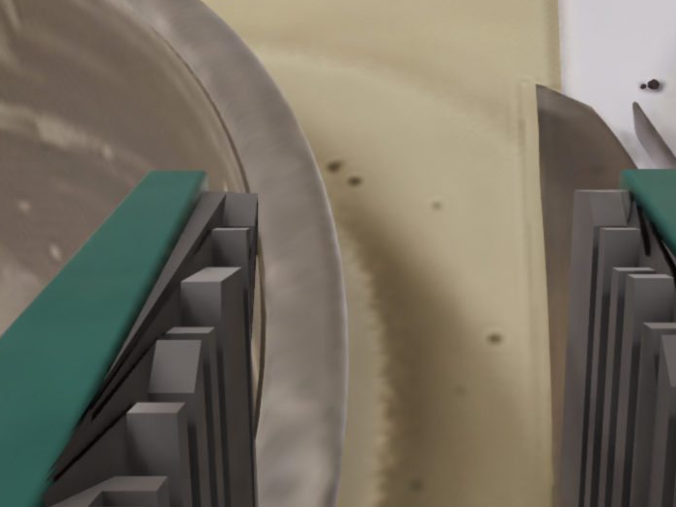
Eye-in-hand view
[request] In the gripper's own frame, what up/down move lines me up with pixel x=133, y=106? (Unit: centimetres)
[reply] down: 2.1 cm
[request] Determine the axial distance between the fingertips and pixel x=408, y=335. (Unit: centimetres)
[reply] approximately 22.3 cm
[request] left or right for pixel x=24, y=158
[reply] left
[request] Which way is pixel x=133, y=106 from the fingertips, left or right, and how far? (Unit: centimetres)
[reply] left: 5.5 cm
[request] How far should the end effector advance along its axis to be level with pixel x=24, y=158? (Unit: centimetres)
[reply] approximately 20.7 cm
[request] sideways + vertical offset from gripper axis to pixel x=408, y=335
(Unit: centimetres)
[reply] right: 0.6 cm, then down: 9.8 cm
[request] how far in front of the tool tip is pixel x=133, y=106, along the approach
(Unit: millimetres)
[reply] approximately 170 mm
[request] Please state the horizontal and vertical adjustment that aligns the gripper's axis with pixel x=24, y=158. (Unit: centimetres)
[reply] left: 9.0 cm, then down: 4.2 cm
